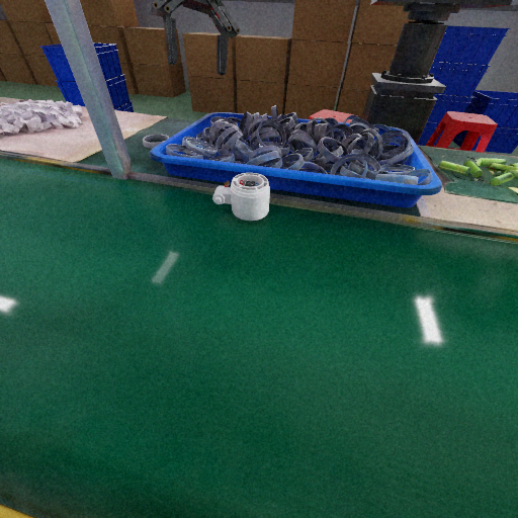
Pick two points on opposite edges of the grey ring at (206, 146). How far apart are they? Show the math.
Physical span ≈ 5.5 cm
Opposite edges: (186, 142), (216, 152)
Apparent span = √((216 - 186)² + (152 - 142)²) = 32 px
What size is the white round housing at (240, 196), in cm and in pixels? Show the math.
Physical span ≈ 8.0 cm
Opposite edges: (213, 196), (268, 196)
Apparent span = 268 - 213 = 55 px
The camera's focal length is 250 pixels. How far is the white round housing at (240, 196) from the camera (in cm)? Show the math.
Depth = focal length · physical span / apparent span = 250 · 8.0 / 55 = 36.4 cm
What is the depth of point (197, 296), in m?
0.273
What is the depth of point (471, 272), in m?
0.314
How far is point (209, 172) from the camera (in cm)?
43.1
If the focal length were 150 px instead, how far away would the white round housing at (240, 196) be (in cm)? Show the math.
Depth = focal length · physical span / apparent span = 150 · 8.0 / 55 = 21.8 cm
